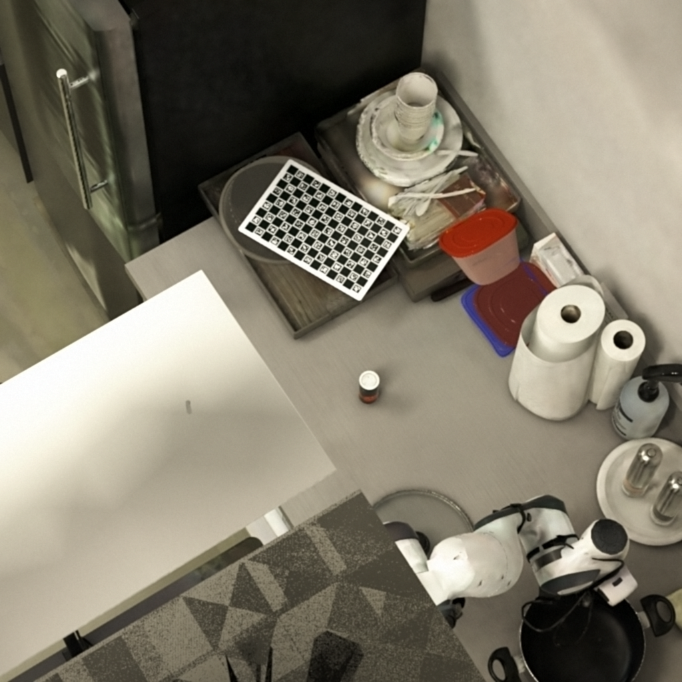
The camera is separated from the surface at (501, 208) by 408 centimeters.
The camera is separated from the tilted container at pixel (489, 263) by 391 centimeters.
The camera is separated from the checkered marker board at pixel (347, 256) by 396 centimeters.
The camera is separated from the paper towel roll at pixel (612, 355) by 371 centimeters.
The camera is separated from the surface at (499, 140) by 404 centimeters.
